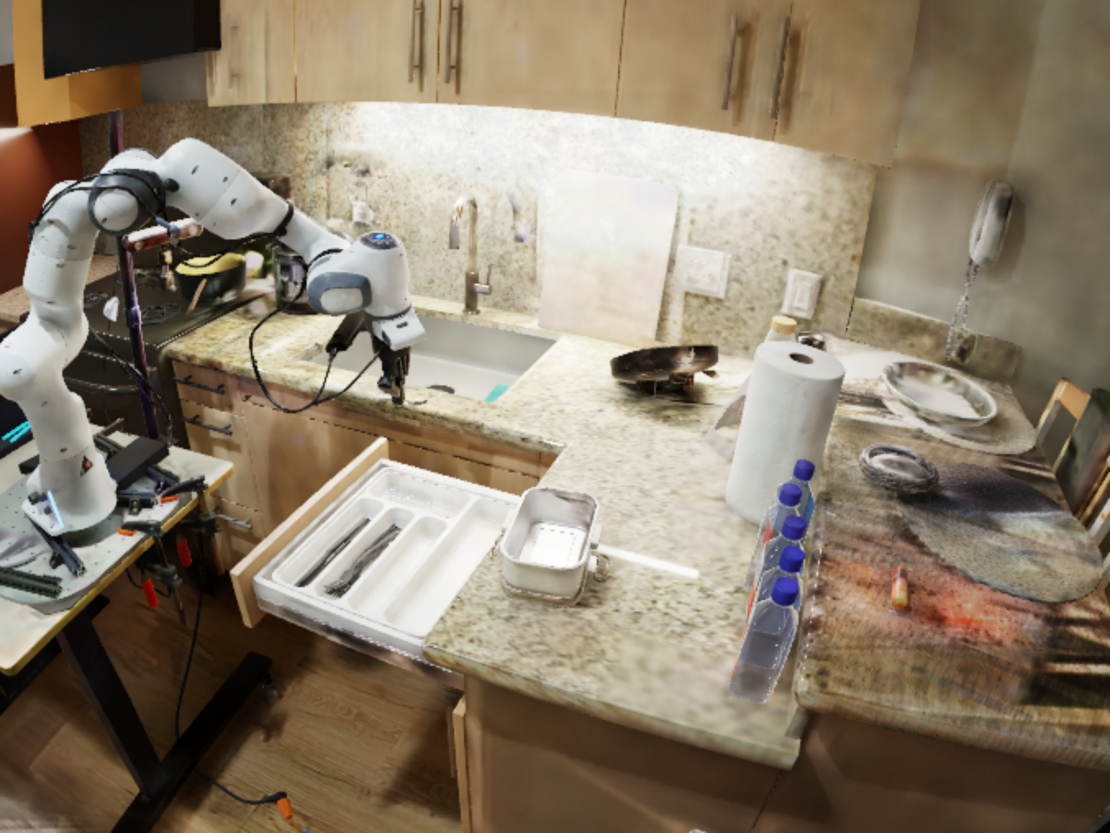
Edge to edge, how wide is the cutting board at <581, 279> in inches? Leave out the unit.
12.3
